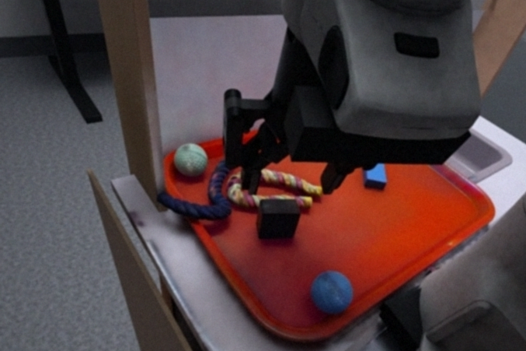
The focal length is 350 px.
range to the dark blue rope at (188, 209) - 36.1 cm.
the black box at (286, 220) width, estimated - 4.8 cm.
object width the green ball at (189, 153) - 3.9 cm.
